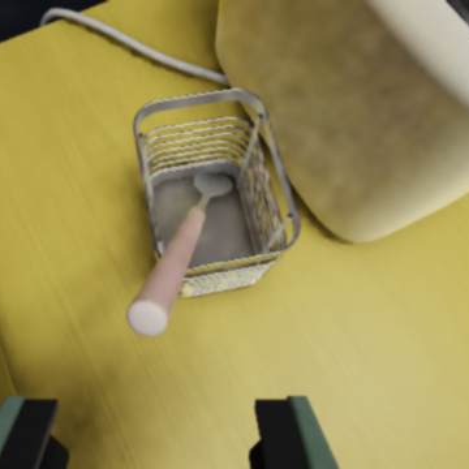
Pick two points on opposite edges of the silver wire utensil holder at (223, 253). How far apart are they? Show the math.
Real size ≈ 12.4 cm
Edge pixels: (199, 93), (237, 290)
Size in the image = √((237 − 199)² + (290 − 93)²) = 201 px
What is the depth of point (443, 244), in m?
0.299
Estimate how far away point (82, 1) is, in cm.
56.9
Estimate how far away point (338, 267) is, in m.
0.293
